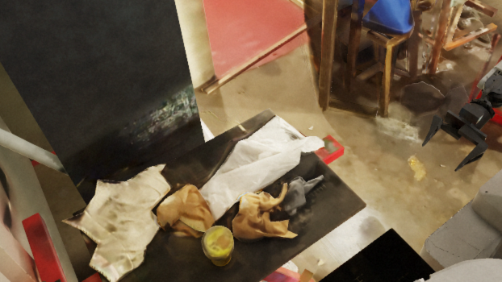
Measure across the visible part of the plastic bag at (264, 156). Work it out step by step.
True size ≈ 31.2 cm
Endpoints: (204, 198), (300, 132)
Size in the image = √((300 - 204)² + (198 - 132)²) = 116 px
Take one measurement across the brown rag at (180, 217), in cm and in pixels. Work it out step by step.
True size ≈ 11.9 cm
Endpoints: (163, 229), (206, 201)
Size in the image = √((206 - 163)² + (229 - 201)²) = 51 px
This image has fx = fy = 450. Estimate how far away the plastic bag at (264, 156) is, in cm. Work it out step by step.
Depth = focal length · true size / size in the image = 450 · 31.2 / 116 = 121.0 cm
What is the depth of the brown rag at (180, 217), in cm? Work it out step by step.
Depth = focal length · true size / size in the image = 450 · 11.9 / 51 = 105.0 cm
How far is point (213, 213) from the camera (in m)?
1.076
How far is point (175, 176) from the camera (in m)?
1.168
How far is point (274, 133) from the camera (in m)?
1.225
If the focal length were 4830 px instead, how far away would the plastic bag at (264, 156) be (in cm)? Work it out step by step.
Depth = focal length · true size / size in the image = 4830 · 31.2 / 116 = 1299.1 cm
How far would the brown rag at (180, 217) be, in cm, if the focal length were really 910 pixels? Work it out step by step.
Depth = focal length · true size / size in the image = 910 · 11.9 / 51 = 212.3 cm
